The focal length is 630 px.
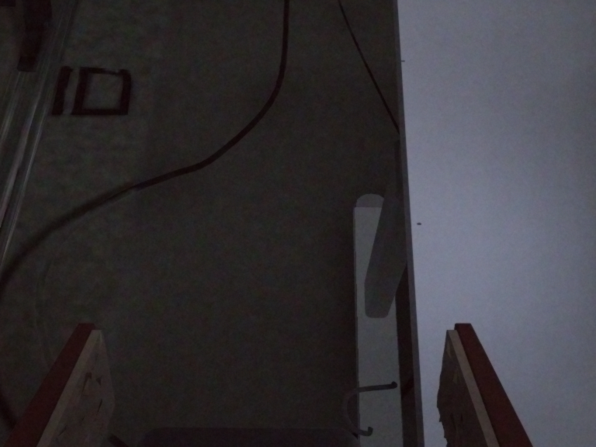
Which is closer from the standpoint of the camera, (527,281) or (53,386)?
(53,386)

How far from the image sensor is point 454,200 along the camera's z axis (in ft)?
1.235

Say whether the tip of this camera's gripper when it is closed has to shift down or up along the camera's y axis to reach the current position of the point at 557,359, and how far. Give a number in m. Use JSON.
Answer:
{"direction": "down", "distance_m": 0.039}

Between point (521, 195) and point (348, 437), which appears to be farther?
point (521, 195)

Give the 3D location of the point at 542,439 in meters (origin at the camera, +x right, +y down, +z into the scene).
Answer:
(0.122, 0.107, 0.314)

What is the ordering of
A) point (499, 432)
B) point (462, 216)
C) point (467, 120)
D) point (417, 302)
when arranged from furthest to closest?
point (467, 120) > point (462, 216) > point (417, 302) > point (499, 432)

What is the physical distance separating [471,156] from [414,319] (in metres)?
0.112

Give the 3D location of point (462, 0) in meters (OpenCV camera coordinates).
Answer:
(0.117, -0.160, 0.452)

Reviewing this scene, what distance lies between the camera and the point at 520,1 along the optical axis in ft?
1.478

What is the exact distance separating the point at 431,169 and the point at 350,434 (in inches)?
13.18

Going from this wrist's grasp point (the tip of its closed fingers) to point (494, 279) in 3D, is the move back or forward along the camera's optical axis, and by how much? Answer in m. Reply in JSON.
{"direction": "forward", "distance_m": 0.208}

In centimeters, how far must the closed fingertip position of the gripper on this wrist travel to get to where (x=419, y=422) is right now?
20.8

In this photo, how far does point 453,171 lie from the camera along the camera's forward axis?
15.19 inches

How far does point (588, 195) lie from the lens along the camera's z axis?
1.238 ft

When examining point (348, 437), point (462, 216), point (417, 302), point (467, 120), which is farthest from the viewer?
point (467, 120)

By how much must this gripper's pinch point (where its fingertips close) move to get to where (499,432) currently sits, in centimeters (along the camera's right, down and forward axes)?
(4.1, 0.4, -3.3)

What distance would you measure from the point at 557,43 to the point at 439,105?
10.1 centimetres

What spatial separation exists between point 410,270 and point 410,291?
1.2 cm

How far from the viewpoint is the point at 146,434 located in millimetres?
65

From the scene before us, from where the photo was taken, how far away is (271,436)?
64mm

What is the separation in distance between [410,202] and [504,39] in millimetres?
148

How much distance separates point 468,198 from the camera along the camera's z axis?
0.377 meters

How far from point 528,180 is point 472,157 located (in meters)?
0.036

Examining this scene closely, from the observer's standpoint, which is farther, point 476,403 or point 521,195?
point 521,195

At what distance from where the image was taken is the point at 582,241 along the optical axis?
1.193ft

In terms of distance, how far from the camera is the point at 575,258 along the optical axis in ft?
1.177

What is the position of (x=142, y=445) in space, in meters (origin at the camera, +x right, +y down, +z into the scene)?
(-0.015, 0.022, 0.062)
